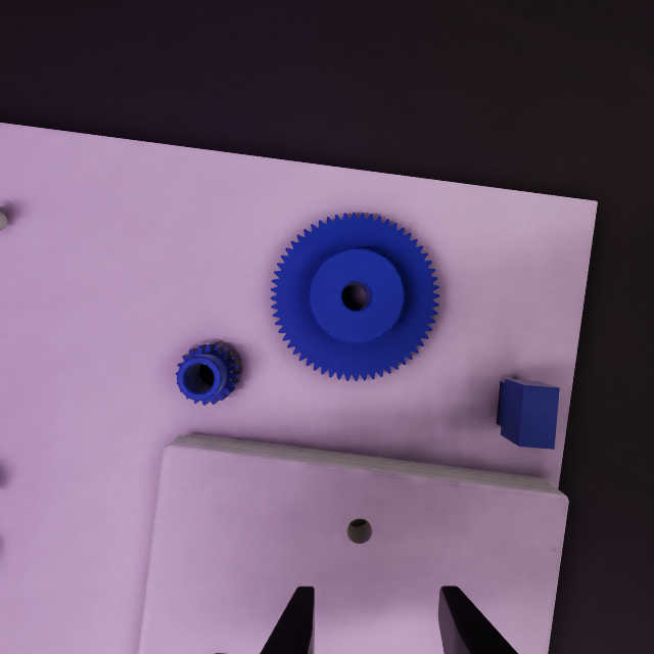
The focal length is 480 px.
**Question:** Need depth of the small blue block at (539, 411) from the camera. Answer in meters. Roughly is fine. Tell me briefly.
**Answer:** I'd say 0.16 metres.

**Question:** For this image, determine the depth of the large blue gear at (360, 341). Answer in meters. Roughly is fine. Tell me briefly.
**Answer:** 0.17 metres.

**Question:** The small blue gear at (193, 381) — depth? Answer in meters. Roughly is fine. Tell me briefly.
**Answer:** Roughly 0.18 metres from the viewpoint.

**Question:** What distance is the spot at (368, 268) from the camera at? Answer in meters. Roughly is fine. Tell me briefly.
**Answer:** The spot at (368, 268) sits about 0.17 metres away.

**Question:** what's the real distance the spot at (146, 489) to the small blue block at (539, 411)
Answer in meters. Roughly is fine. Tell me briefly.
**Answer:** Around 0.15 metres.

